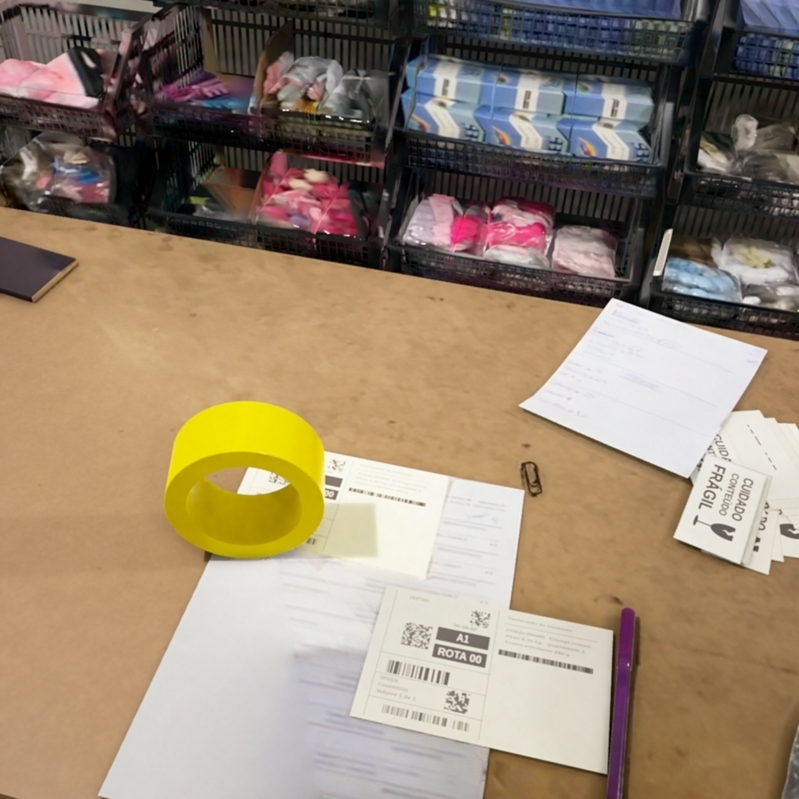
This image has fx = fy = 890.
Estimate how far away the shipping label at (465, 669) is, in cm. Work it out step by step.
True size ≈ 15.4 cm
Edge pixels: (369, 647), (609, 702)
Size in pixels = sqrt((609 - 369)^2 + (702 - 647)^2) = 246 px
Depth = focal length * true size / size in pixels = 890 * 15.4 / 246 = 55.7 cm
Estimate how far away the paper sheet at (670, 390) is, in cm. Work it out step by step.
True size ≈ 15.0 cm
Edge pixels: (574, 348), (728, 415)
Size in pixels = sqrt((728 - 574)^2 + (415 - 348)^2) = 168 px
Depth = focal length * true size / size in pixels = 890 * 15.0 / 168 = 79.5 cm
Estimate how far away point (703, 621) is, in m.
0.606
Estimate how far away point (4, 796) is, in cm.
49.6
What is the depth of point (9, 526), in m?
0.641
